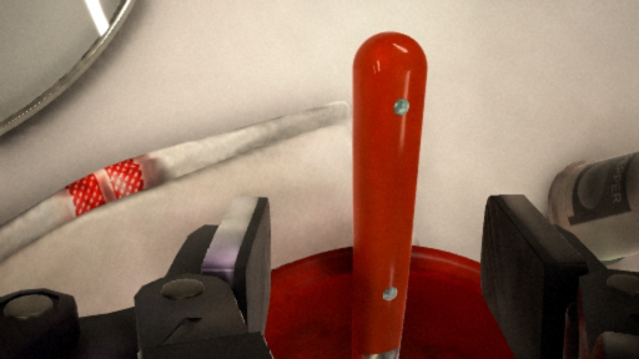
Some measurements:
1. Camera distance of pixel (443,228)?
approximately 26.7 centimetres
2. How far away does the red-handled spoon near (385,211) sit from the point where this was shot?
approximately 16.0 centimetres
3. Estimate depth: pixel (171,294).
approximately 8.3 centimetres
4. At what distance from the camera does pixel (484,31) appear?
approximately 29.6 centimetres
5. Quick one: depth of pixel (570,276)?
approximately 9.3 centimetres
6. What's the distance from my viewpoint to pixel (257,308)?
approximately 10.8 centimetres
